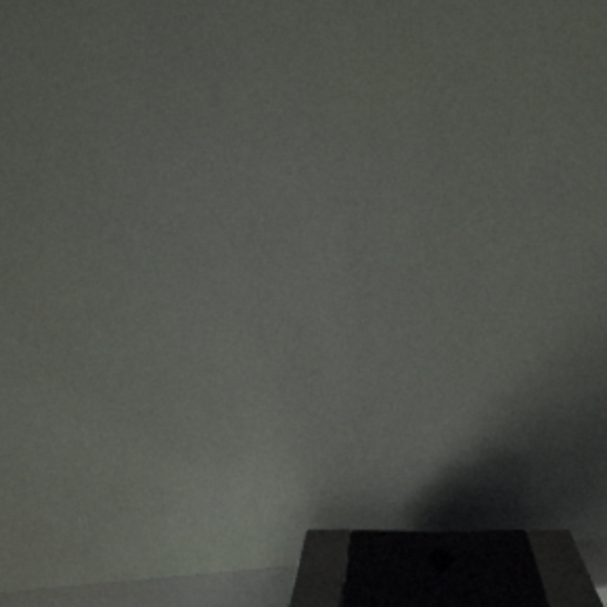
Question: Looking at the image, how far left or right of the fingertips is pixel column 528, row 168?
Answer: 1.0 centimeters right

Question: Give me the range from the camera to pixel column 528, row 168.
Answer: ~7.6 centimeters

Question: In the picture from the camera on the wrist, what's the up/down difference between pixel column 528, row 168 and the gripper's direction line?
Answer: 4.6 centimeters up

